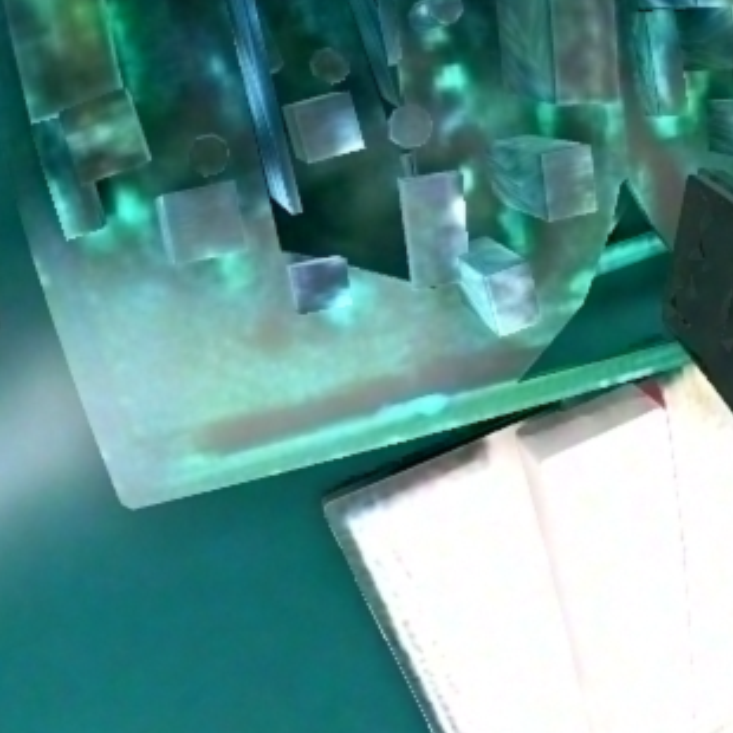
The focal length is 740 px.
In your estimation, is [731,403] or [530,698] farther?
[530,698]

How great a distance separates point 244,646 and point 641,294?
11.3 centimetres

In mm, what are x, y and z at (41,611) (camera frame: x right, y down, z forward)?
(-69, 51, 140)

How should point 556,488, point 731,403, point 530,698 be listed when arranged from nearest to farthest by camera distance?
1. point 731,403
2. point 556,488
3. point 530,698

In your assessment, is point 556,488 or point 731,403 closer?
point 731,403

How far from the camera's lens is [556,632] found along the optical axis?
0.165m

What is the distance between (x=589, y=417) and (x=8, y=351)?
0.108 meters

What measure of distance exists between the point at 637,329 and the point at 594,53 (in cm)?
7.2

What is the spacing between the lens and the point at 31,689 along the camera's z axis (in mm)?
147

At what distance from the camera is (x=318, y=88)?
11.1 cm

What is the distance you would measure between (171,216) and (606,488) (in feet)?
0.313

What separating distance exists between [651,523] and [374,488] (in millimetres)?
57

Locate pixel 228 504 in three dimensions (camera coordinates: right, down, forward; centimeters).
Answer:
(-2.7, 2.7, 13.9)

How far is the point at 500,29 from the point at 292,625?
0.124 metres

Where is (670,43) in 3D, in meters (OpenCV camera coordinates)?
(0.045, -0.049, 0.097)

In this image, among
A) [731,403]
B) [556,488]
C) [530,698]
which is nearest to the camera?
[731,403]

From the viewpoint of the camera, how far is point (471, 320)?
0.112 meters

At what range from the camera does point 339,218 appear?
0.391ft

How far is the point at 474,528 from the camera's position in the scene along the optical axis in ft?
0.484

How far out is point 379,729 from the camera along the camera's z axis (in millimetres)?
171

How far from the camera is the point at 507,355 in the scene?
115 millimetres

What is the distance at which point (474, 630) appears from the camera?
159 mm
